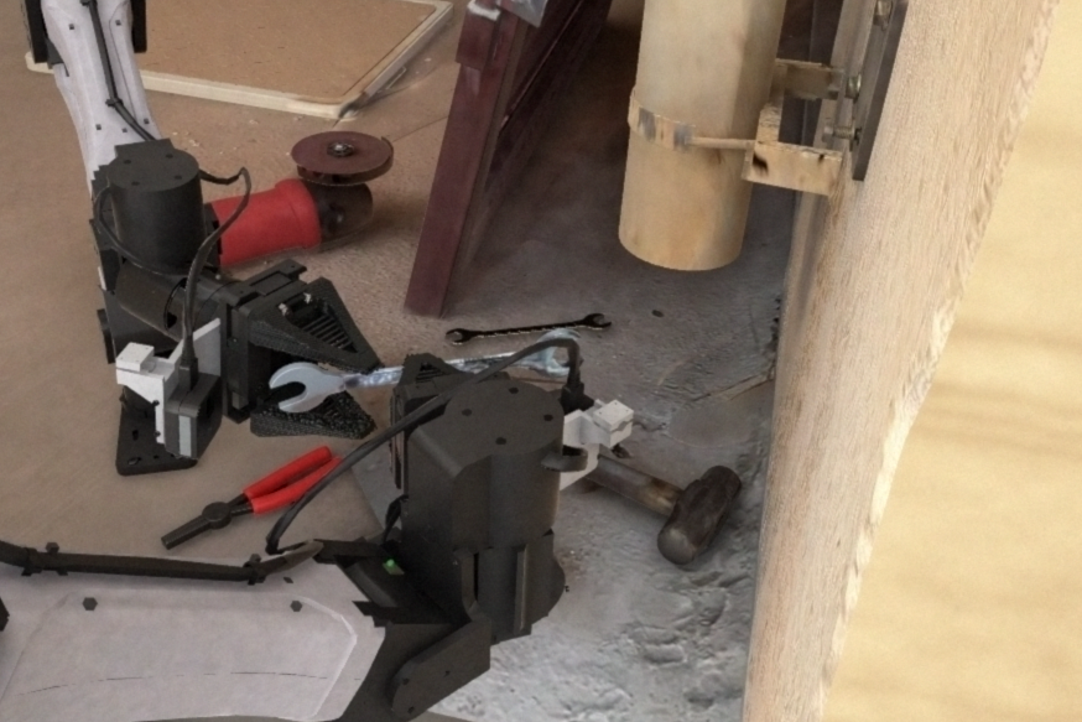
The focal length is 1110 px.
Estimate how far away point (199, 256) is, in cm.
67.2
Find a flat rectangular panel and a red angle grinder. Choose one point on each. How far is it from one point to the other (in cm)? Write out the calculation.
Flat rectangular panel: pixel (313, 53), depth ~ 181.5 cm
Red angle grinder: pixel (327, 180), depth ~ 127.3 cm
Offset across the image ~ 30.9 cm
Depth offset = 181.5 - 127.3 = 54.2 cm
Straight-line distance = sqrt(offset across the image**2 + depth offset**2) = sqrt(30.9**2 + 54.2**2) = 62.4 cm
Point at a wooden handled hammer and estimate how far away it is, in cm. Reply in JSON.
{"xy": [713, 504], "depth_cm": 95.9}
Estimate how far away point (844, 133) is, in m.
0.647
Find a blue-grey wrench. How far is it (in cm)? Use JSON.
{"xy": [327, 384], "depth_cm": 68.5}
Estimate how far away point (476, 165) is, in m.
1.123
